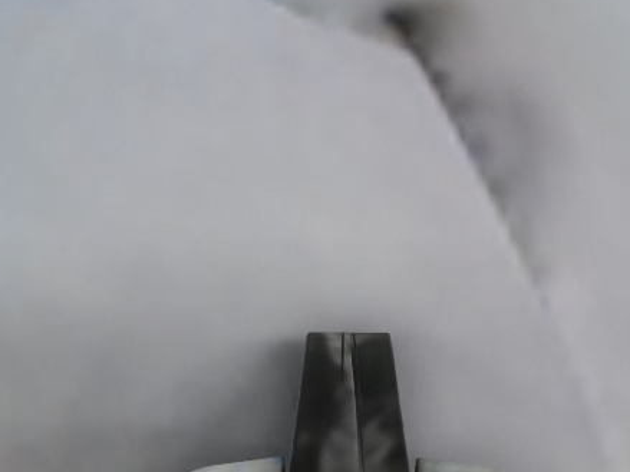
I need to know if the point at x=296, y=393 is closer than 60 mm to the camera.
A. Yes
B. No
B. No
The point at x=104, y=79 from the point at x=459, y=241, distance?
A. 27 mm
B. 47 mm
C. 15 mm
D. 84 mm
D. 84 mm
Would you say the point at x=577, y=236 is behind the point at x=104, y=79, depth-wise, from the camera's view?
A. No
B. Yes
A. No
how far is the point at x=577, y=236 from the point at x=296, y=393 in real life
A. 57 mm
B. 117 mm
A. 57 mm
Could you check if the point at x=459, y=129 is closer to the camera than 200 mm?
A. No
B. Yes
B. Yes
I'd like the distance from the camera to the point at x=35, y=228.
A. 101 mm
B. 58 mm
A. 101 mm
